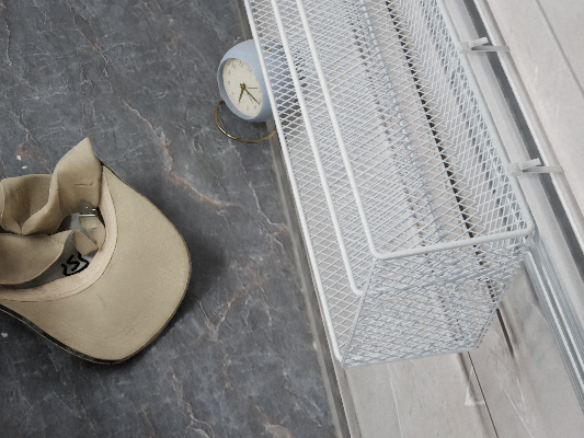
Can you tell me which is farther away, point x=160, y=206 or the white wire mesh basket located at x=370, y=292?
Options: the white wire mesh basket located at x=370, y=292 | point x=160, y=206
point x=160, y=206
which of the beige cap located at x=125, y=264 and point x=52, y=44 does the camera see from farther away
Options: point x=52, y=44 | the beige cap located at x=125, y=264
point x=52, y=44
Compare the depth of the light blue round clock located at x=237, y=66 and point x=529, y=159; which is closer to the camera?
Options: the light blue round clock located at x=237, y=66 | point x=529, y=159
point x=529, y=159
camera to point x=442, y=345 longer than camera to point x=63, y=327?
Options: Yes | No
No
